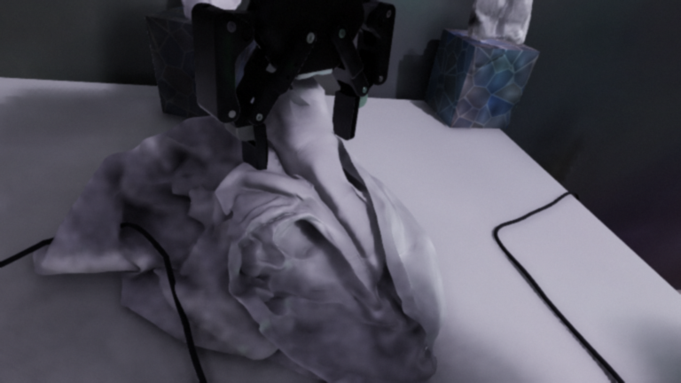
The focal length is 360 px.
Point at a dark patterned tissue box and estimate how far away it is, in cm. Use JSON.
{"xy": [486, 91], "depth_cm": 53.8}
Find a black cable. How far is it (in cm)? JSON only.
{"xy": [532, 213], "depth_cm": 39.7}
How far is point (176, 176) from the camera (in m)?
0.275
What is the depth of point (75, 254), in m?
0.238
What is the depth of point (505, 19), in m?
0.447
